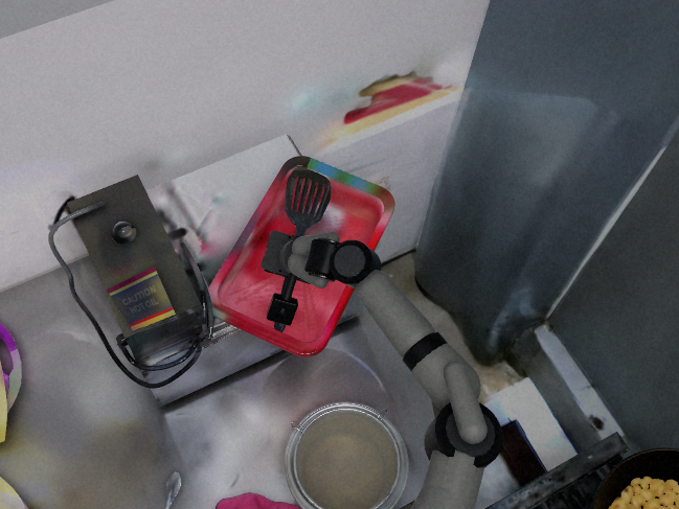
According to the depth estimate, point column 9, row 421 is 150 centimeters from the camera.
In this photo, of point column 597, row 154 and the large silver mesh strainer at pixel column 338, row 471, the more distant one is point column 597, row 154.
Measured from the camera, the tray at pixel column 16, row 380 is 151 centimeters away.
